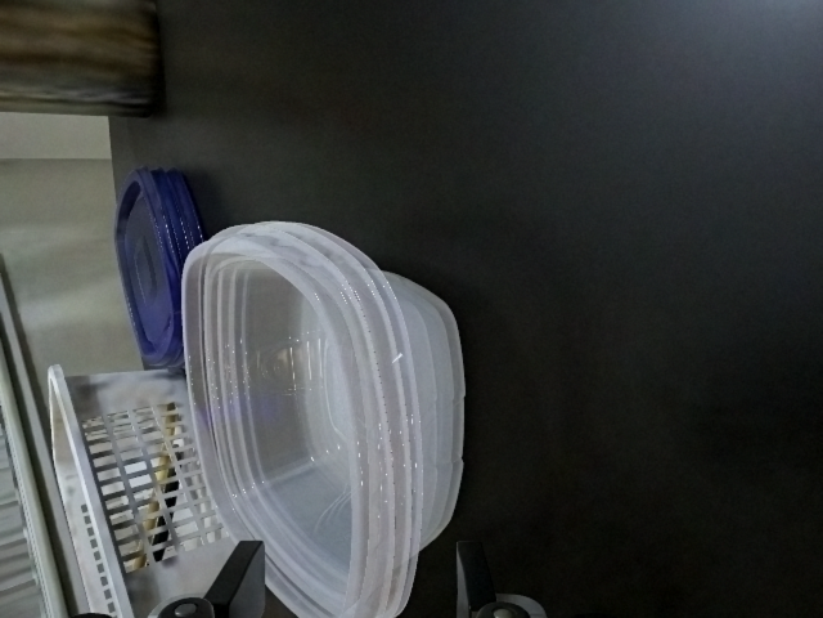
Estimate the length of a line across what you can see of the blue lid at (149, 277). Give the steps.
Physical size: about 17.8 cm
Endpoints: (129, 173), (167, 365)
Apparent size = sqrt((167 - 129)^2 + (365 - 173)^2) = 196 px
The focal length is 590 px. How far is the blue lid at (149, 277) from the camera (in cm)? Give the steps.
Depth = focal length * physical size / apparent size = 590 * 17.8 / 196 = 53.6 cm
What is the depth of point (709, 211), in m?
0.17
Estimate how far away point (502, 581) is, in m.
0.27
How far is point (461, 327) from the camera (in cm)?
26.4
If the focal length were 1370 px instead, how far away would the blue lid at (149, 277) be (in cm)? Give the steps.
Depth = focal length * physical size / apparent size = 1370 * 17.8 / 196 = 124.4 cm
